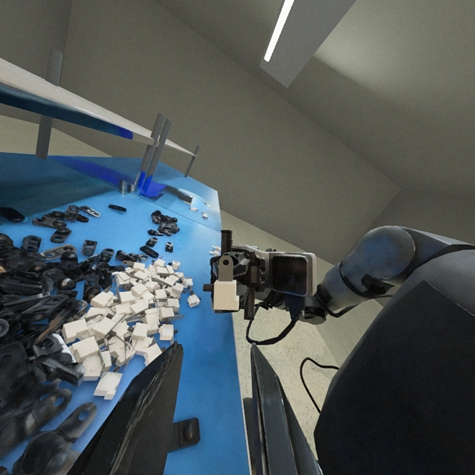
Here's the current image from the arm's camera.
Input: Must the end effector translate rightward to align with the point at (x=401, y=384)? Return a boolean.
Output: true
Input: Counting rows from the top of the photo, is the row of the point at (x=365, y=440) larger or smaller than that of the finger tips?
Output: larger
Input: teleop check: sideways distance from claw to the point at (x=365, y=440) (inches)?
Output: 4.9 right
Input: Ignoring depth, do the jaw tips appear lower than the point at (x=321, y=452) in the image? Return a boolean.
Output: false
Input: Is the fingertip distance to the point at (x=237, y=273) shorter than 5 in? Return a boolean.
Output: true
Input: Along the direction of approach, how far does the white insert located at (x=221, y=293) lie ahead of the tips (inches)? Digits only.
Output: 1.1
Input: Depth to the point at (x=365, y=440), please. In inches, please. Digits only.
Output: 5.9
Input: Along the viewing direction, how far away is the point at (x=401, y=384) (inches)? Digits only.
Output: 5.2
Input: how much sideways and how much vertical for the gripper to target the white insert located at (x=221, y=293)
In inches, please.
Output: 0.0 right, then 0.3 up
